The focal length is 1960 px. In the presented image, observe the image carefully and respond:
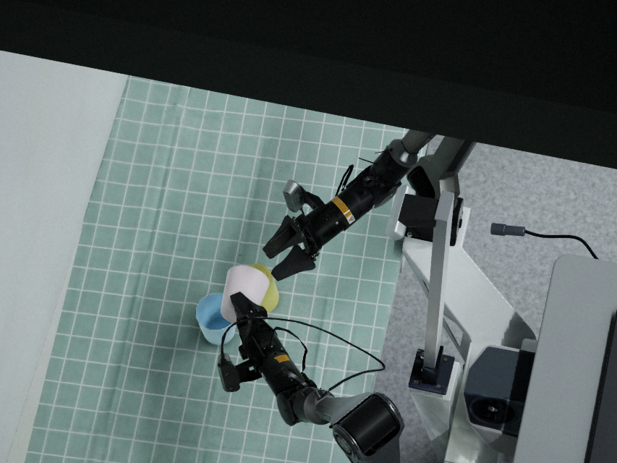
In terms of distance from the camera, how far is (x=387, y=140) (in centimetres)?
377.1

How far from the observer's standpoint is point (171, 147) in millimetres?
3776

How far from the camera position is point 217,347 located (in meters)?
3.56

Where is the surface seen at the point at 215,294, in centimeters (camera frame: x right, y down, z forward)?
(-16.8, 11.3, 352.7)

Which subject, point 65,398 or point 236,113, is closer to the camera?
point 65,398

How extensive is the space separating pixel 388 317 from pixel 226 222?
1.175ft

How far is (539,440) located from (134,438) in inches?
28.08

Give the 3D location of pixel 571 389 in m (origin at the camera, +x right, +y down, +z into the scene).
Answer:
(0.458, 0.276, 3.419)

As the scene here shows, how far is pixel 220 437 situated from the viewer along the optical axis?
347.8 cm

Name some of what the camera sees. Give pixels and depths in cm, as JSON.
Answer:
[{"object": "pink cup", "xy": [245, 281], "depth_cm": 336.5}]

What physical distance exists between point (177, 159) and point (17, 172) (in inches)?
23.62

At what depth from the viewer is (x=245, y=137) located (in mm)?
3782

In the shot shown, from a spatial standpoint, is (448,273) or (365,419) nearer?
(365,419)

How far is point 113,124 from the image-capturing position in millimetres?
3801

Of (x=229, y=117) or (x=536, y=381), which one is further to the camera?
(x=229, y=117)

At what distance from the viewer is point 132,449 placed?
3.47 meters

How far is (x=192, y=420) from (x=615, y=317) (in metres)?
0.77

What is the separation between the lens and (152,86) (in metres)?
3.85
